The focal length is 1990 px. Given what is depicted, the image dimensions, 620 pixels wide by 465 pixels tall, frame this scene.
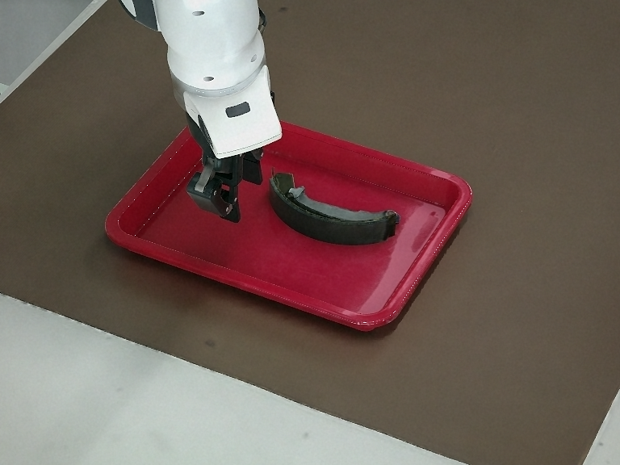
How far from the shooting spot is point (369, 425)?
6.296 ft

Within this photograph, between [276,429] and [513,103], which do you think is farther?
[513,103]

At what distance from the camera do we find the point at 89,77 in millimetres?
2340

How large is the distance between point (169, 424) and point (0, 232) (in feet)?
1.110

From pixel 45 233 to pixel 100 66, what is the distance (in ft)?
1.013

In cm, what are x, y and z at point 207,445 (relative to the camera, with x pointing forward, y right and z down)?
(189.5, -9.8, 20.3)

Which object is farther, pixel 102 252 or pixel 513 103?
pixel 513 103

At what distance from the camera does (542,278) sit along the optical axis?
2.089 metres

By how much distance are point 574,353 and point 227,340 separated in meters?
0.350

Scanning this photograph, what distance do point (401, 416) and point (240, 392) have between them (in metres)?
0.160

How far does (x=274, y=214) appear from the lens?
2152 mm

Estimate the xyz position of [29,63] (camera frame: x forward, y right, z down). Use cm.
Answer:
(358.4, -50.6, -30.5)

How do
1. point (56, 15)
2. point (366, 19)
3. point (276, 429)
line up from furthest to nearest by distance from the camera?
point (56, 15)
point (366, 19)
point (276, 429)

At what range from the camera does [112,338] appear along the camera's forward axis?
200.4 centimetres

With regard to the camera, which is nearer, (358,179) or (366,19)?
(358,179)

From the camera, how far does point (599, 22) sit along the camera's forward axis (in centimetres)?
245.6

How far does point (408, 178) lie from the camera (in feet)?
7.137

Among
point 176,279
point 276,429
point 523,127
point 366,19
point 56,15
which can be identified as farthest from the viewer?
point 56,15

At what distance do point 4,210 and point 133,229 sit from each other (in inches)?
5.82

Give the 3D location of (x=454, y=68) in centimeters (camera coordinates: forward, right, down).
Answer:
(237.3, 17.2, -19.6)

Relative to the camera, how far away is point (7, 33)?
3476 millimetres

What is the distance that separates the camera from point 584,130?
228.6cm

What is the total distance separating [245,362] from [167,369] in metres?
0.077
